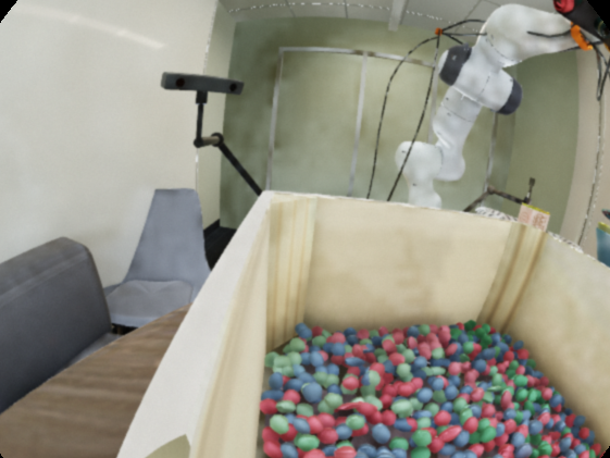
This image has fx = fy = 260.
Which has the larger distance to the camera, the spot at pixel (321, 301) or the gravel at (462, 448)?

spot at pixel (321, 301)

Estimate the distance between the camera and the spot at pixel (411, 248). [centimetres]

9

Estimate the real-world distance between the spot at pixel (315, 396) and the gravel at (462, 448). [centimetres]

5

Does the spot at pixel (159, 256) appear deeper in the image than the spot at pixel (315, 396)? Reply YES or NO.

YES.

From the camera's point of view, is the spot at pixel (426, 384) or the spot at pixel (115, 163) farther away?

spot at pixel (115, 163)

I want to know how far the spot at pixel (110, 121) is from the camera. [centimetres]

94

